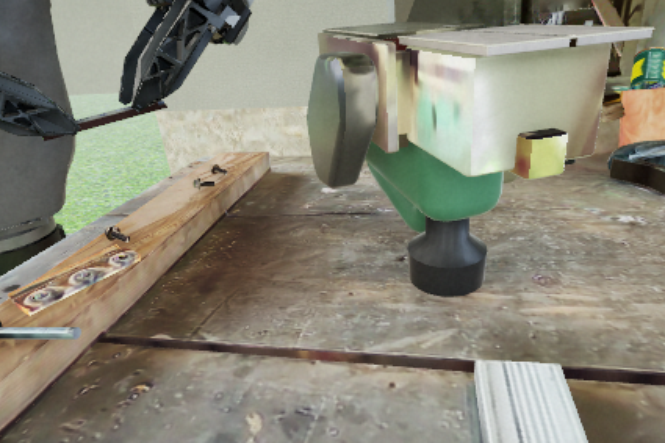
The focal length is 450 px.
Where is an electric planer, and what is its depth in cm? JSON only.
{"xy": [535, 82], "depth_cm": 19.6}
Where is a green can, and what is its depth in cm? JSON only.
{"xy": [650, 60], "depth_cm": 124.9}
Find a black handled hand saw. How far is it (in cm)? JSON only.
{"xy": [653, 165], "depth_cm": 42.5}
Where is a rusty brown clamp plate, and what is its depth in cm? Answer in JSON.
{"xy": [68, 285], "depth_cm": 28.7}
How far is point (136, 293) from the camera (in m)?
0.32
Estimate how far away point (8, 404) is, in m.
0.22
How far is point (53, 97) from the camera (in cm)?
43.3
